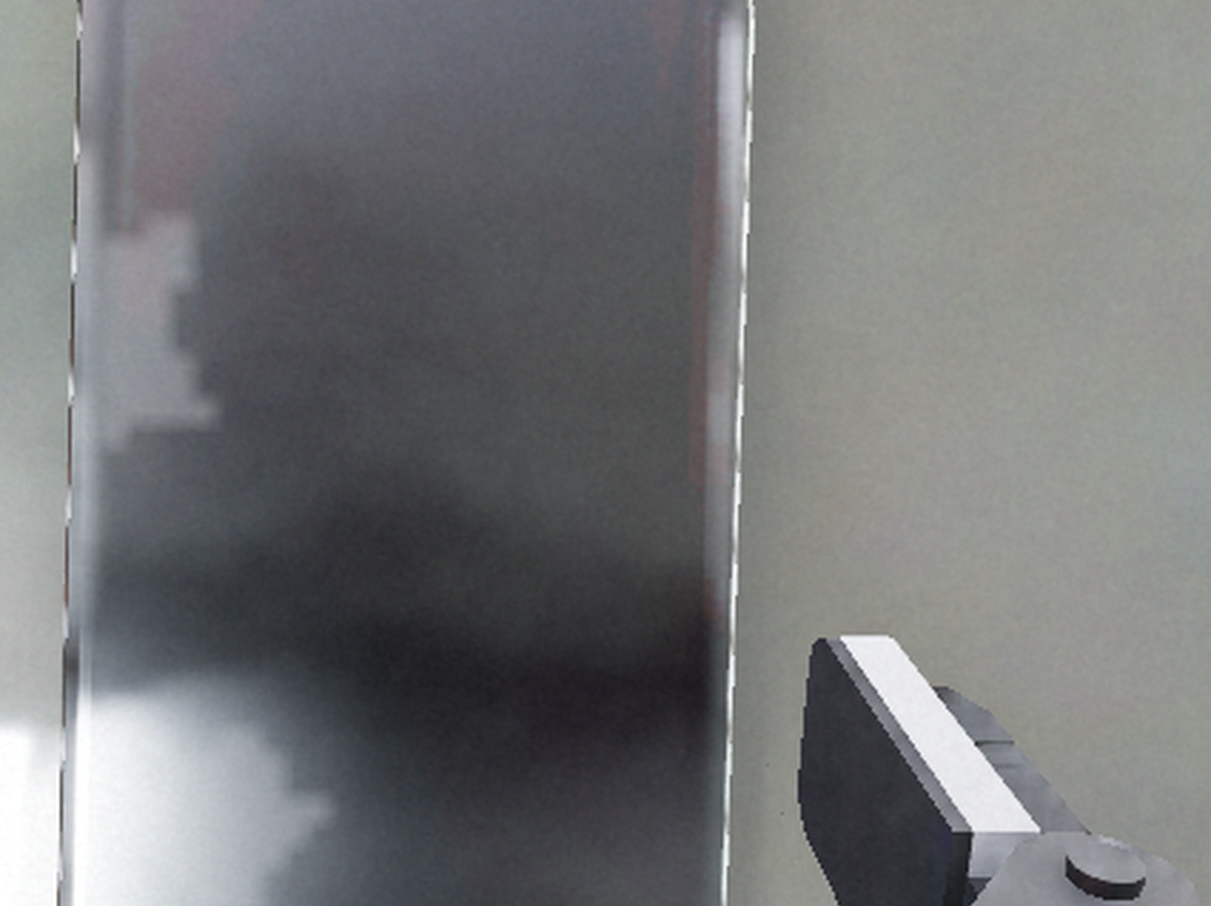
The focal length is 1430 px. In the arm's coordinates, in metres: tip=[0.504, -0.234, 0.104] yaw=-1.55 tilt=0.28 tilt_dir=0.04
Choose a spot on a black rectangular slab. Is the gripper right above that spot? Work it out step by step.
Black rectangular slab: pixel (314, 121)
Where the gripper would land: (387, 670)
Error right in the image ≈ -0.009 m
Error up in the image ≈ 0.063 m
Image right, in the arm's axes = (cos(yaw), sin(yaw)) = (cos(-1.55), sin(-1.55)) = (0.021, -1.000)
Image up, in the arm's axes = (-sin(yaw), cos(yaw)) = (1.000, 0.021)
Move = error right · image right + error up · image up = -0.009 · (0.021, -1.000) + 0.063 · (1.000, 0.021) = (0.063, 0.010) m
Goal = tip + move = (0.504, -0.234) + (0.063, 0.010) = (0.567, -0.224) m
Length of the move = √(0.063² + 0.010²) = 0.064 m
Lined up (within 0.02 m)? 0.064 ≥ 0.02, so no
